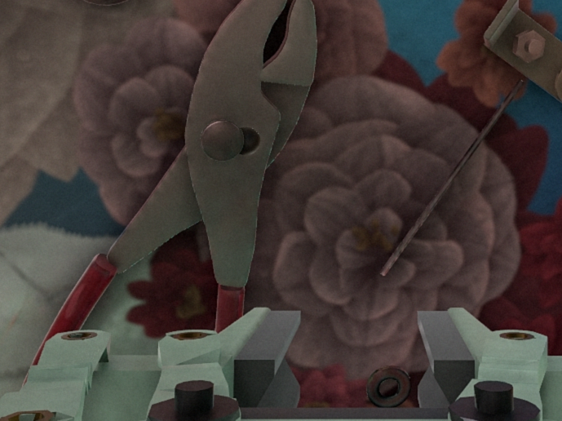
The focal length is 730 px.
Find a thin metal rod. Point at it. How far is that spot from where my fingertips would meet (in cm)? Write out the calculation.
Where the fingertips would meet: pixel (359, 354), depth: about 18.2 cm
Thin metal rod: pixel (407, 238), depth: about 23.2 cm
Ahead = object depth - fingertip depth = 23.2 - 18.2 = 5.0 cm
Right of the fingertips: about 1.4 cm
Down from the fingertips: about -2.0 cm
Total distance = sqrt(ahead^2 + right^2 + down^2) = sqrt(5.0^2 + 1.4^2 + (-2.0)^2) = 5.6 cm
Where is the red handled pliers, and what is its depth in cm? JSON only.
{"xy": [256, 113], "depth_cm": 20.9}
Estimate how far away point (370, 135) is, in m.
0.226
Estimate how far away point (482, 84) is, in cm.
22.9
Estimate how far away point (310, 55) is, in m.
0.209
